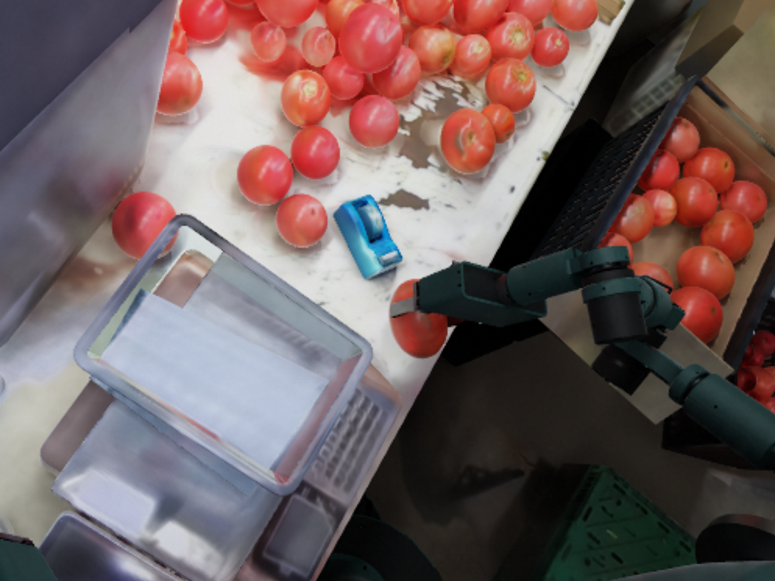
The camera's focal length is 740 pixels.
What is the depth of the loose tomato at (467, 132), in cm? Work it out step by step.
Physical size ≈ 9.7 cm
Edges: (467, 109), (467, 174)
Apparent size = 174 - 109 = 65 px
Depth = focal length × physical size / apparent size = 740 × 9.7 / 65 = 110.4 cm
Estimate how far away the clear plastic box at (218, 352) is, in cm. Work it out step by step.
Physical size ≈ 27.6 cm
Edges: (123, 282), (328, 434)
Apparent size = √((328 - 123)² + (434 - 282)²) = 255 px
Depth = focal length × physical size / apparent size = 740 × 27.6 / 255 = 80.1 cm
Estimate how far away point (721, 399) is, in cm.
91.9
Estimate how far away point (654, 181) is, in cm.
135.8
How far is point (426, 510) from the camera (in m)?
1.87
